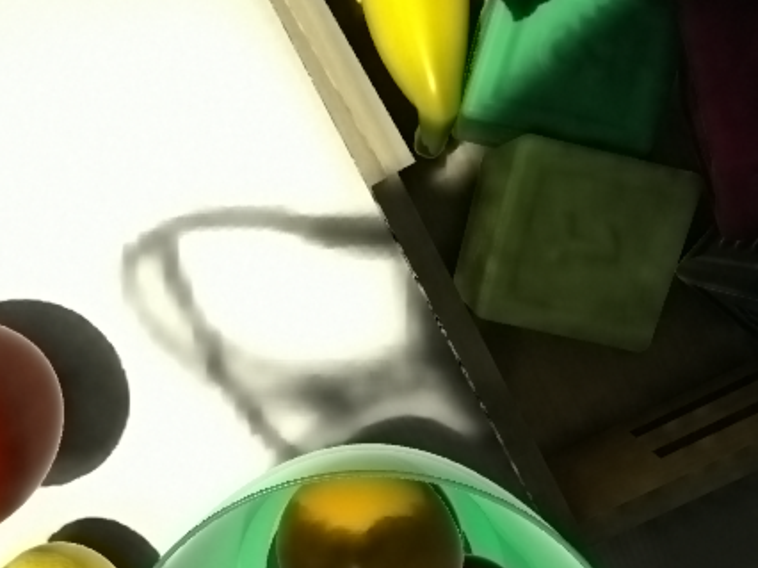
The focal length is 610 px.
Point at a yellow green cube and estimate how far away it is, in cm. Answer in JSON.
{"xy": [609, 273], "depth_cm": 17.6}
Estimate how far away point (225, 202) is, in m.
0.230
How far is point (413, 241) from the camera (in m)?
0.180
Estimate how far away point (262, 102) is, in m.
0.223
